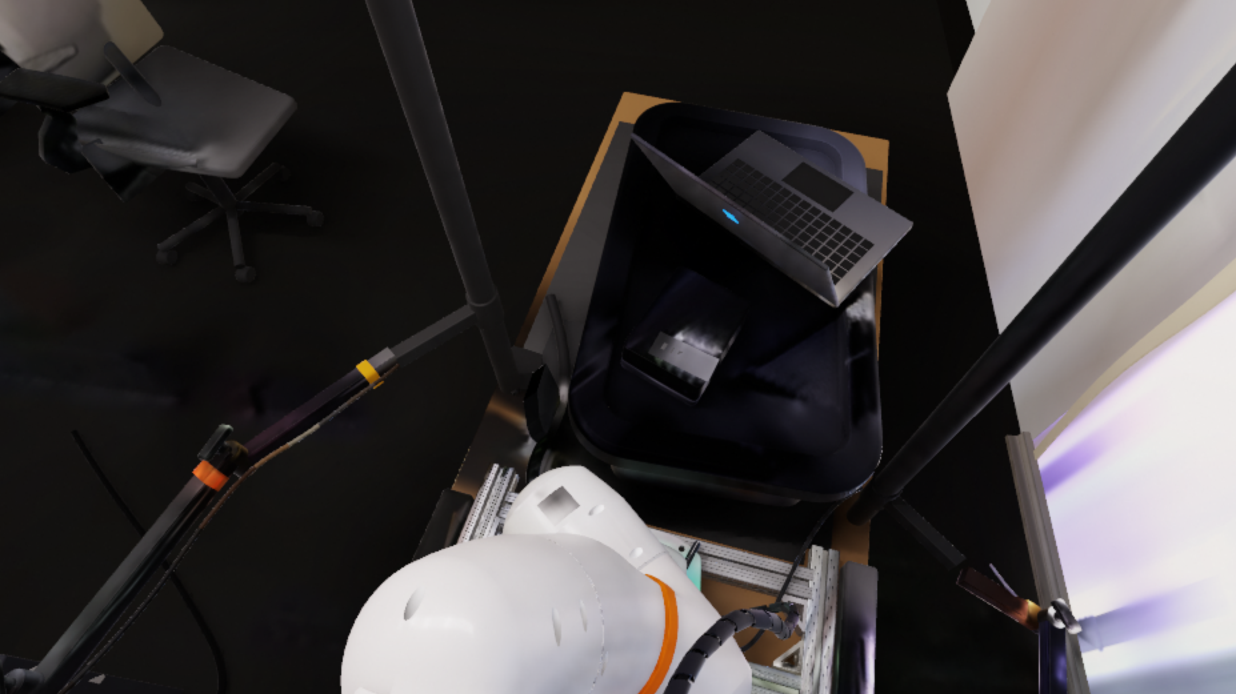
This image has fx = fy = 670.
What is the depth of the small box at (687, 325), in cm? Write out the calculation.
True size ~ 16.2 cm
Opposite edges: (653, 384), (714, 282)
Size in pixels = sqrt((714 - 653)**2 + (384 - 282)**2) = 119 px
Depth = focal length * true size / size in pixels = 670 * 16.2 / 119 = 91.2 cm
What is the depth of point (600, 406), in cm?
81.9
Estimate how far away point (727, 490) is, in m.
0.942
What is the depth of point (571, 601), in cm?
35.2
